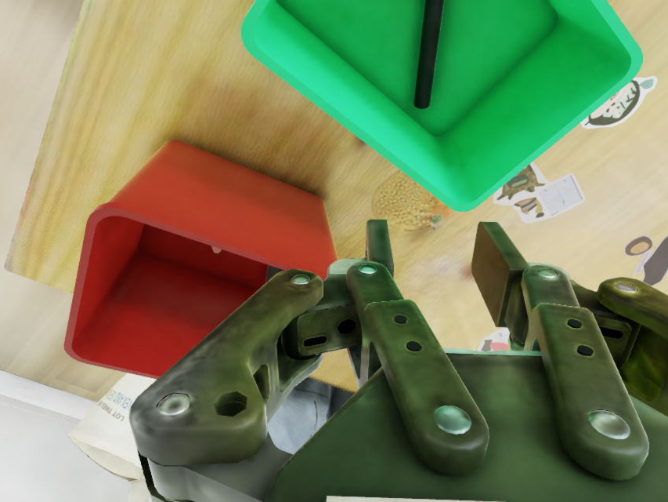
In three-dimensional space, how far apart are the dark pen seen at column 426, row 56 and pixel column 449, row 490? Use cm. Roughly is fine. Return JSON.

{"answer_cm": 23}

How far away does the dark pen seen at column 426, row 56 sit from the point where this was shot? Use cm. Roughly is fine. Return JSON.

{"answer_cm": 24}

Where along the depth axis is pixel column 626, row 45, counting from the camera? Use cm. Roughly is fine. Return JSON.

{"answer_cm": 18}

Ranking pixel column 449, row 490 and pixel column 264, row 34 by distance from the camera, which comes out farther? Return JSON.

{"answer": "pixel column 264, row 34"}

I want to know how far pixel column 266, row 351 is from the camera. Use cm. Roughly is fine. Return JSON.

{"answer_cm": 10}

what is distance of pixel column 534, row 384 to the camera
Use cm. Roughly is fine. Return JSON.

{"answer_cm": 9}

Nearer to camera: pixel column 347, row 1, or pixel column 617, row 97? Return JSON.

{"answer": "pixel column 347, row 1"}

